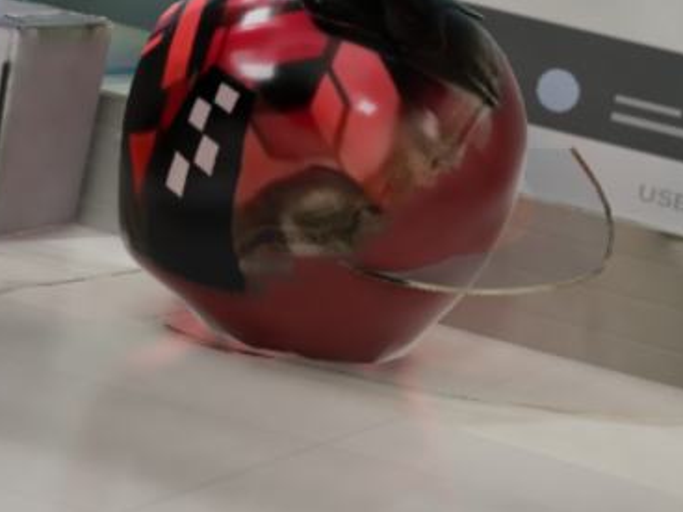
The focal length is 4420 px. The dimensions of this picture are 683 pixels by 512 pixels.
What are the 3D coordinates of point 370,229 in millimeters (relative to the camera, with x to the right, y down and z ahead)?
(18, -17, 2797)

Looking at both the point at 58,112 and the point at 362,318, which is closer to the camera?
the point at 362,318

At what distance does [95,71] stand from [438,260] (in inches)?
16.22

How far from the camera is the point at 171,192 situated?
283.3 cm

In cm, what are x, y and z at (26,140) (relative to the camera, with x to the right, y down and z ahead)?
(-21.9, -8.1, 307.2)

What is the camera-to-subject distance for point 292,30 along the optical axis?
111.23 inches

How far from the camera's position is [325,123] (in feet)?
9.176

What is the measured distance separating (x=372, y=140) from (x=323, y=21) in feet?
0.291

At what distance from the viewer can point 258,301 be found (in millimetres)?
2833

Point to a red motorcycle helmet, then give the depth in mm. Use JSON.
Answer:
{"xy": [242, 190], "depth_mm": 2810}

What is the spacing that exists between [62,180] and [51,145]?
0.126 feet

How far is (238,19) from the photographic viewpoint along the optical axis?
284.4cm

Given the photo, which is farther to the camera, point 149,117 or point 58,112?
point 58,112

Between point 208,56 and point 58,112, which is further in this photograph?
point 58,112

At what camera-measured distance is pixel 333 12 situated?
281.3 centimetres

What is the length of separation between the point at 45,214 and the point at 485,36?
40.4 centimetres

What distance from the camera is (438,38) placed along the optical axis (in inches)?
111.55

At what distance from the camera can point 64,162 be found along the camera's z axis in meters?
3.133
